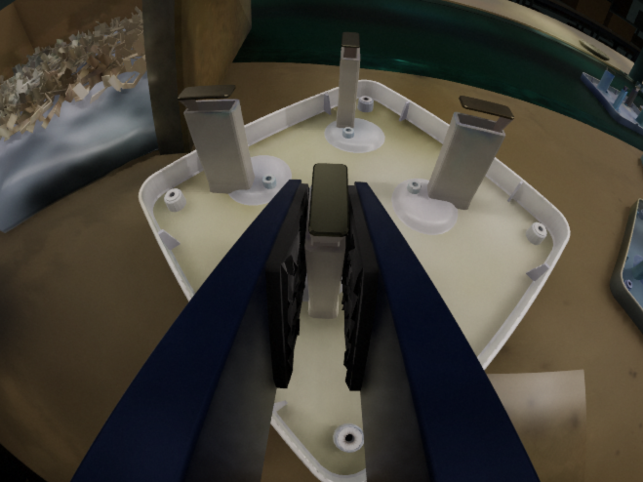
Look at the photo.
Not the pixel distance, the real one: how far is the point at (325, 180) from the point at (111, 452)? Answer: 62 mm
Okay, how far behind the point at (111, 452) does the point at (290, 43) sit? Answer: 333 mm
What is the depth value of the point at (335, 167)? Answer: 70 mm
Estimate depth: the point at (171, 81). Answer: 172 mm
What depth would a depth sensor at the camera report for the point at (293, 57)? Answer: 310 mm
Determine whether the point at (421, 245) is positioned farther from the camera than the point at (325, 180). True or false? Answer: true
